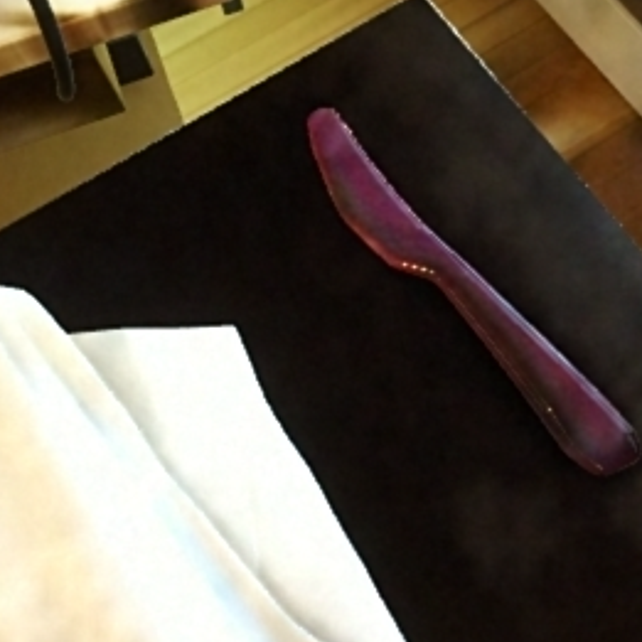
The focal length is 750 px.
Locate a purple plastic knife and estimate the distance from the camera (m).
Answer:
[571, 407], 0.255 m

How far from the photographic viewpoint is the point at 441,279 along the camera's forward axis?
0.903 ft

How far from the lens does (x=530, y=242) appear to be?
0.283 m

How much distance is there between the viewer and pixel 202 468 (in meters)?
0.253

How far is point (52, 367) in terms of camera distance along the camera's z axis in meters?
0.249

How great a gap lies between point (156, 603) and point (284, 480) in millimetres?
56

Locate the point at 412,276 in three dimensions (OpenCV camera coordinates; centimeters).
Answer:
(3.5, -1.7, 28.3)

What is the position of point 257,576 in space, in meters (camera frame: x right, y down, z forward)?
(-0.020, 0.082, 0.245)

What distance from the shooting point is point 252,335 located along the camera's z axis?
28.1 cm

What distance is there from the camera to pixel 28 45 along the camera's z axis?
0.345 meters

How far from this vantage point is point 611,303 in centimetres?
27.4

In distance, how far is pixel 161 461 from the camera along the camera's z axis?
0.255m
